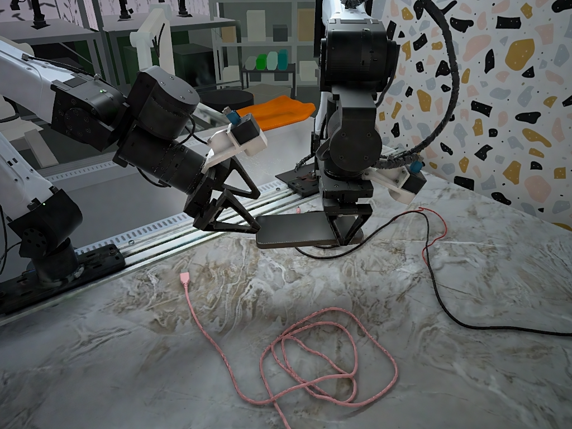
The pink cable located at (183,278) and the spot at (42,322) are 8.5 inches apart.
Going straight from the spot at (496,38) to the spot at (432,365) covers 29.0 inches.
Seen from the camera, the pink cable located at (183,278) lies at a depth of 26.5 inches.
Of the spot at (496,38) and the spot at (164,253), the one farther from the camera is the spot at (496,38).
